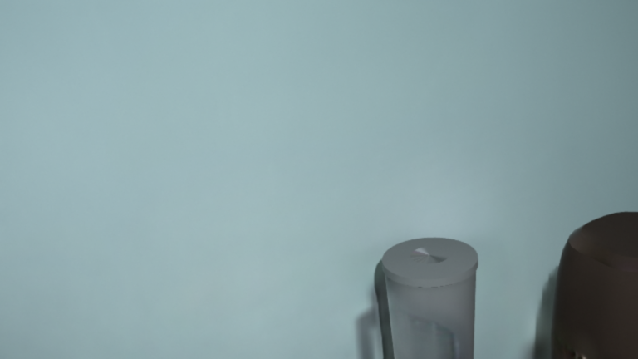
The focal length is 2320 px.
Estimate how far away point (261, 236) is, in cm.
354.5
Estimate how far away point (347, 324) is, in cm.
370.5
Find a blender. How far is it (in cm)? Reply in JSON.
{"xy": [423, 305], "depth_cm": 355.6}
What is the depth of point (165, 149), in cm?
339.0
